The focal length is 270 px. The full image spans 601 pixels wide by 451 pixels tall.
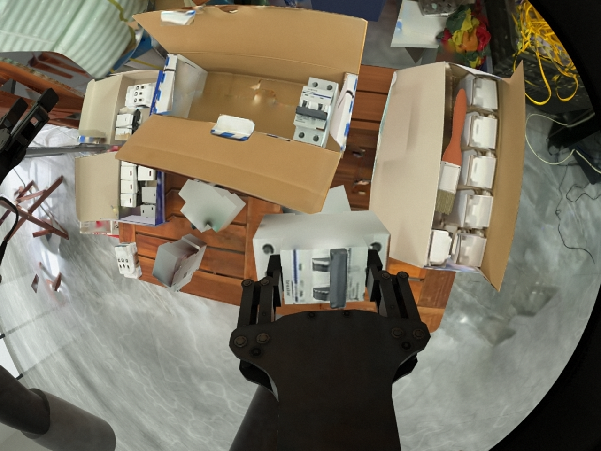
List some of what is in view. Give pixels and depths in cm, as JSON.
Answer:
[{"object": "long open cardboard box", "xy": [240, 104], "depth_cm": 40.1}]

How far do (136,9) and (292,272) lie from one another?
78.7cm

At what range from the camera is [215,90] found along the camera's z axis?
40.3 cm

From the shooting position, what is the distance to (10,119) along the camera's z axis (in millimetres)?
157

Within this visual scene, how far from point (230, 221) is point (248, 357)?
1.143 ft

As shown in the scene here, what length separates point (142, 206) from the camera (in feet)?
1.412

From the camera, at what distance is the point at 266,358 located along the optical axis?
10.3 cm

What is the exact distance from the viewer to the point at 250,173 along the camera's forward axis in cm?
27.4

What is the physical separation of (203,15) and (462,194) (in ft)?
1.240

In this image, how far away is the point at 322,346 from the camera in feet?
0.351

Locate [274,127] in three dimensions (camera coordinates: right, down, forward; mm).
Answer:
(-39, -150, 399)

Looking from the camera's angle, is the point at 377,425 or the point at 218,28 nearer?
the point at 377,425

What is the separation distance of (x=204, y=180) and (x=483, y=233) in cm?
34.7

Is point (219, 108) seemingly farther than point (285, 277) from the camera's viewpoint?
Yes

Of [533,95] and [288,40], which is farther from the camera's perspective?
[533,95]

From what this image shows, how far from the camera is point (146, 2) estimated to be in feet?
1.554

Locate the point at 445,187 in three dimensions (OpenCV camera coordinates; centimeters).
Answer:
(18.4, -4.9, 31.0)

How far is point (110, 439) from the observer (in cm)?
27.3
